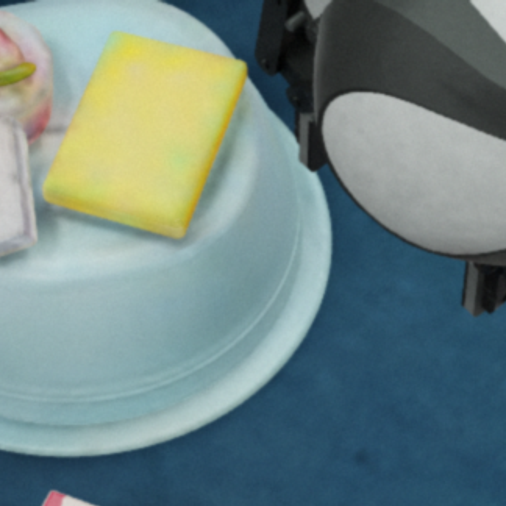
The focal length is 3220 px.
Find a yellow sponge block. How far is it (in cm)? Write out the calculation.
Location: (139, 102)
Endpoints: (78, 105), (215, 159)
Size in the image = √((215 − 78)² + (159 − 105)²) = 147 px
True size ≈ 7.2 cm
Distance from the camera = focal length × true size ÷ size in the image = 3220 × 7.2 ÷ 147 = 157.7 cm
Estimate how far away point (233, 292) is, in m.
1.549
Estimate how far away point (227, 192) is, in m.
1.530
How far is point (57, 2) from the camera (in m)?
1.593
